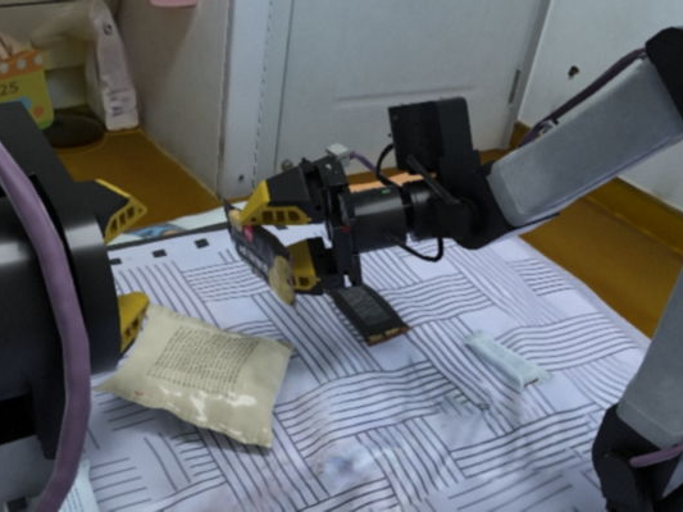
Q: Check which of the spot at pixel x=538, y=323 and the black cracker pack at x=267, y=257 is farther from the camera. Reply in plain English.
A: My answer is the spot at pixel x=538, y=323.
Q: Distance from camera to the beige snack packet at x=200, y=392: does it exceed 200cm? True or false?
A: False.
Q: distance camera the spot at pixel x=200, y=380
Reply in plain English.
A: 72.6cm or so.
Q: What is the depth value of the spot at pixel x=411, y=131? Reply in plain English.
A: 69.0cm from the camera.
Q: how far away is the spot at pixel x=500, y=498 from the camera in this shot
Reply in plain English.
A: 70.1cm.
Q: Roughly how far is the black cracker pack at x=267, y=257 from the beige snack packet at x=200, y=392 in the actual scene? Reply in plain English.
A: My estimate is 14.3cm.
